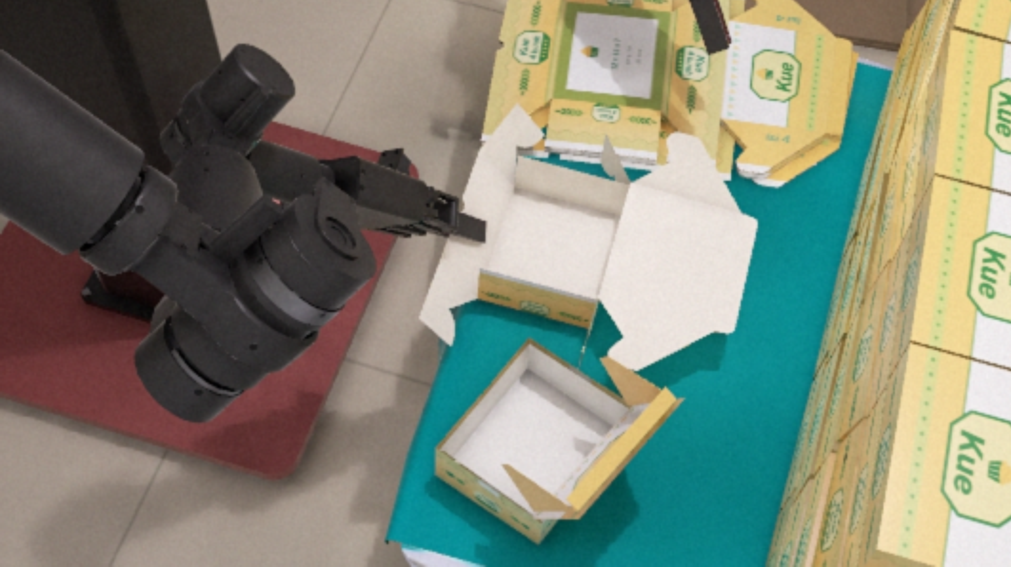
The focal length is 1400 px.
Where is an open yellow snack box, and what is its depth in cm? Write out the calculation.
Location: (570, 425)
Opposite edges: (486, 509), (613, 359)
Span in pixels = √((613 − 486)² + (509 − 359)²) = 197 px
True span ≈ 19.0 cm
Distance = focal length × true span / span in pixels = 1400 × 19.0 / 197 = 135.0 cm
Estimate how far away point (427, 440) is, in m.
1.356
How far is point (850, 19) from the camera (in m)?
2.102
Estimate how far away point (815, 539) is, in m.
1.125
